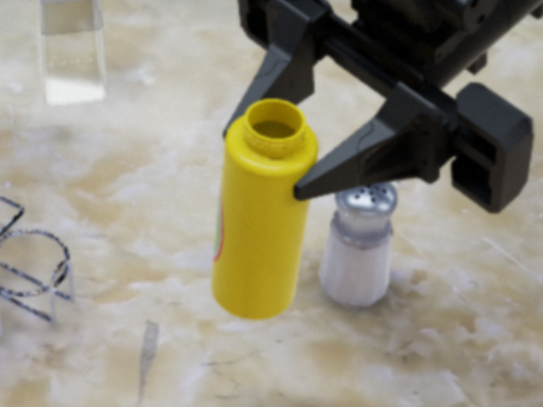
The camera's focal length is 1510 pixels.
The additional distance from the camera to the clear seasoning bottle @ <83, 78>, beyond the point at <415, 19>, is 0.300 meters.
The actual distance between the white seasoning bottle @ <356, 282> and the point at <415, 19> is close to 0.235 meters.
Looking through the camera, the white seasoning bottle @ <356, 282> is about 0.945 meters away.
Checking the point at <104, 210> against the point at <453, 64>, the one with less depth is the point at <453, 64>.
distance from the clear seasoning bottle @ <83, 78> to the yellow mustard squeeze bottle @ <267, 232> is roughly 0.337 meters
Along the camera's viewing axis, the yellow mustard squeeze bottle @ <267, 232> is 0.764 meters out.
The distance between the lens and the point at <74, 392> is 0.912 meters.
